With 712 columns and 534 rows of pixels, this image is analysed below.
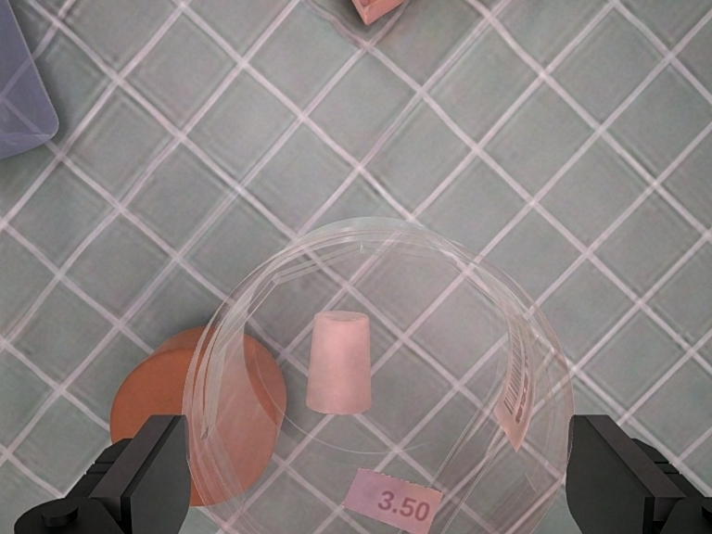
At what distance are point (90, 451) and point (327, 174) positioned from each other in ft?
0.637

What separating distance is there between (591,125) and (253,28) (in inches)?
6.78

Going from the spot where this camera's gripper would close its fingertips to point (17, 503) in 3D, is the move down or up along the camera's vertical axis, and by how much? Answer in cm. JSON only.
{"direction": "down", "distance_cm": 8.8}

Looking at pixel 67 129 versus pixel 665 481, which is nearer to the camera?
pixel 665 481

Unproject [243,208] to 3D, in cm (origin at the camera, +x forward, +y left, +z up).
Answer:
(33.2, 5.7, 3.0)

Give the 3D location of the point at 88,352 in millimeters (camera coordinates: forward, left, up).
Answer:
(343, 139, -45)

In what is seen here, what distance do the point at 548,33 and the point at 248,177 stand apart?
0.532 feet

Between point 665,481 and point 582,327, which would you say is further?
point 582,327

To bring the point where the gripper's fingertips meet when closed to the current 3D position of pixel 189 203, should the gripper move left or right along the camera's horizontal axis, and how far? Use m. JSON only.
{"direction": "left", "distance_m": 0.089}

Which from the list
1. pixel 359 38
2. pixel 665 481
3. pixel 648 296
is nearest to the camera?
pixel 665 481

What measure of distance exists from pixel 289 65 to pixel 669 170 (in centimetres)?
19.6

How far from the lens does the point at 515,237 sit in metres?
0.335

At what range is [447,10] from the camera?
318mm

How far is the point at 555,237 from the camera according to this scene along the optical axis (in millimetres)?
335

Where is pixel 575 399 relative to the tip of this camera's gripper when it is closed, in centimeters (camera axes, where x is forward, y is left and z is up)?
(20.3, -11.1, -3.0)

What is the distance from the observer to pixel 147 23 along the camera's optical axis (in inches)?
12.51

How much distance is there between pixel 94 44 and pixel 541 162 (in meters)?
0.227

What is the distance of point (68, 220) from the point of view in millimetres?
332

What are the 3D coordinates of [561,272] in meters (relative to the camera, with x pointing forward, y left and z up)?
(0.338, -0.105, -0.003)

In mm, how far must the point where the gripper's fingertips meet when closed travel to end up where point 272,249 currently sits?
202

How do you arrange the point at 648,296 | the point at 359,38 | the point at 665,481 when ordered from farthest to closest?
the point at 648,296 → the point at 359,38 → the point at 665,481

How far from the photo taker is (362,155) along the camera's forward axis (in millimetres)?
328

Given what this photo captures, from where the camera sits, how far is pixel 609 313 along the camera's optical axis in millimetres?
341

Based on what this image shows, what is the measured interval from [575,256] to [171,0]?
23.6 centimetres

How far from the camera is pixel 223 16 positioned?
1.042 feet

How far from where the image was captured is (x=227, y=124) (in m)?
0.325

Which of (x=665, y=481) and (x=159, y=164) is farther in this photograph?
(x=159, y=164)
